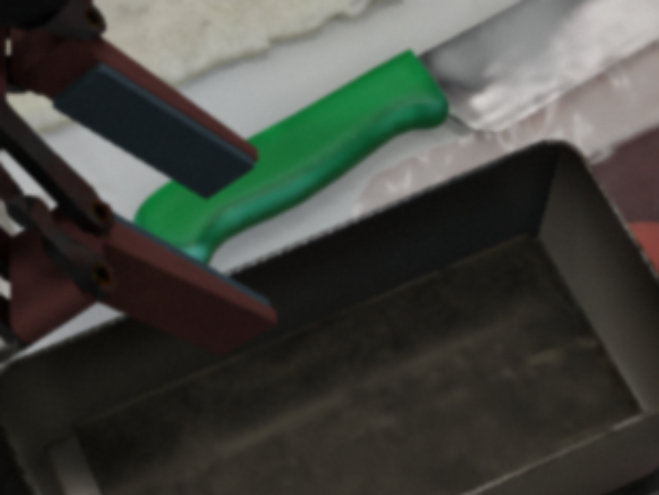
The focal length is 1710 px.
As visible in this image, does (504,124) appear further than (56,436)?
Yes

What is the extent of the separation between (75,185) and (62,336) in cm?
25.6

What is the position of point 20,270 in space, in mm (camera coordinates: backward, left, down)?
(-406, 74, 6)

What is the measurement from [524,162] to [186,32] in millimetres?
168

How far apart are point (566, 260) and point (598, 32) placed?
4.17 inches

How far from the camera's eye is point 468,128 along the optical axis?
68.9cm

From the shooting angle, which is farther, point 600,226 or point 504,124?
point 504,124

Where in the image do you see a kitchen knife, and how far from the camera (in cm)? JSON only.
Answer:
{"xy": [566, 47], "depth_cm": 69.7}

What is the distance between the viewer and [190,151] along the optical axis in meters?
0.473

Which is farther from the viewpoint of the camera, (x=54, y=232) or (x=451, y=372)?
(x=451, y=372)

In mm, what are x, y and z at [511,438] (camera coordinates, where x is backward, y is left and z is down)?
(-624, -66, 69)

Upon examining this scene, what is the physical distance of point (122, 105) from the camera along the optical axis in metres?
0.455

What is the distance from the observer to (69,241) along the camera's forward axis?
0.389 m

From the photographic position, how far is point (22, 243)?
41.0 cm

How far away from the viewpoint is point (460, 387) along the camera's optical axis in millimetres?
633

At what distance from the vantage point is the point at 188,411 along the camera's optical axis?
62.8cm

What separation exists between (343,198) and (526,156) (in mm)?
98

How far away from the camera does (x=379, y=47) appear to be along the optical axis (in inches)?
27.76

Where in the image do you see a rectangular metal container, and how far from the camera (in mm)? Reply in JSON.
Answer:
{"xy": [79, 374], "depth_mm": 589}
